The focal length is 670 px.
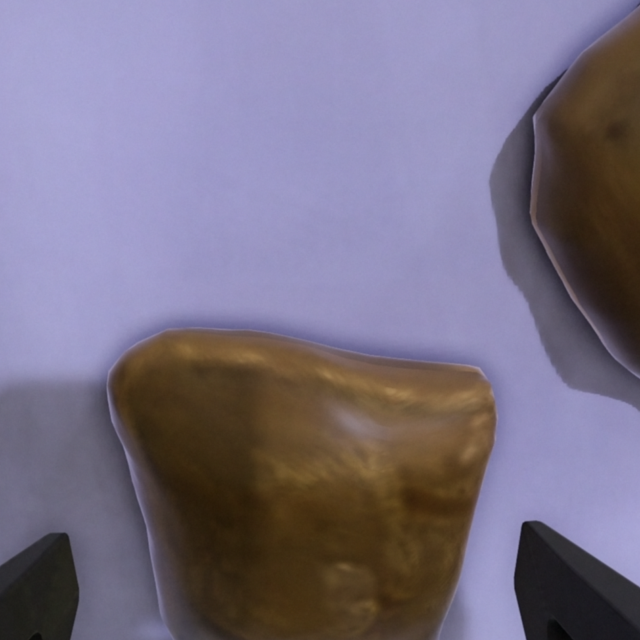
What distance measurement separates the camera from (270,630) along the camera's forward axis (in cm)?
10.7

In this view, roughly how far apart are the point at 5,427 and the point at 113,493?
0.02m

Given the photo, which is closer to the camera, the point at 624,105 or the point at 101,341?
the point at 624,105

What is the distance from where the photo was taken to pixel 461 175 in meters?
0.11

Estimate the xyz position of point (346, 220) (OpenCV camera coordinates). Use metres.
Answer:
(0.004, -0.016, 0.109)

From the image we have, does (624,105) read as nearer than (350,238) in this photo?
Yes

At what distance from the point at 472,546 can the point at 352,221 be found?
0.07 m

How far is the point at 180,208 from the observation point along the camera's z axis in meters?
0.11

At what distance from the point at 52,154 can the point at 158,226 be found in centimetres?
1.9

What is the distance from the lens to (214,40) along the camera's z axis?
98mm

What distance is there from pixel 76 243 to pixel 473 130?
0.07 metres

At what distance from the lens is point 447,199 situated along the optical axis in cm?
10.8

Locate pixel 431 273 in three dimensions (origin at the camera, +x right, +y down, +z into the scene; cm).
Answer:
(1.9, -0.8, 11.3)

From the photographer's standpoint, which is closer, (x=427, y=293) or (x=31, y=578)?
(x=31, y=578)

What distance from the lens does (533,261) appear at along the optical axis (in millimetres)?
113

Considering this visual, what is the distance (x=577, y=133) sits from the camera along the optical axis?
0.09 metres

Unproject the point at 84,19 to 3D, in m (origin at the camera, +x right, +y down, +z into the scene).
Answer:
(-0.034, -0.043, 0.096)

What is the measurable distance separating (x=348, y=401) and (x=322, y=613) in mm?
35

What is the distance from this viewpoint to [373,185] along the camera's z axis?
0.351ft

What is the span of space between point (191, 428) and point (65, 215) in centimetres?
4.0

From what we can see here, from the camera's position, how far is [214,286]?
11.3 cm
